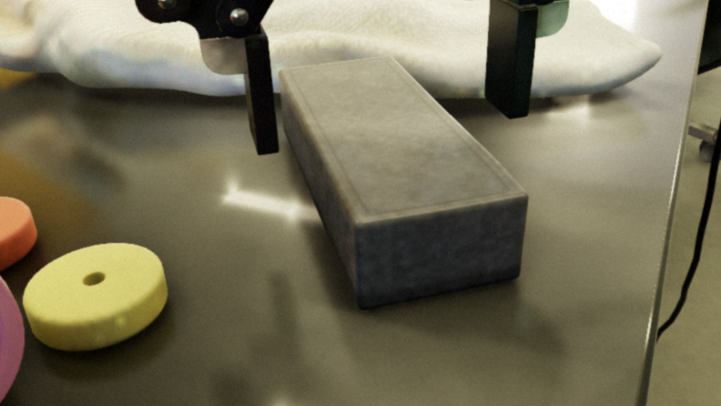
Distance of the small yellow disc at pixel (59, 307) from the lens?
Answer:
About 180 mm from the camera.
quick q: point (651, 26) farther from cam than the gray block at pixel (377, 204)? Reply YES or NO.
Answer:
YES
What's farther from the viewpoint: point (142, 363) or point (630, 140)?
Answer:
Point (630, 140) is farther.
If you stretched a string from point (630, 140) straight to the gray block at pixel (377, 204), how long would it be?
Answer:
approx 143 mm
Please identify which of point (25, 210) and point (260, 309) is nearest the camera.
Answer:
Point (260, 309) is nearer the lens.
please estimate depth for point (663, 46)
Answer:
Looks like 377 mm.
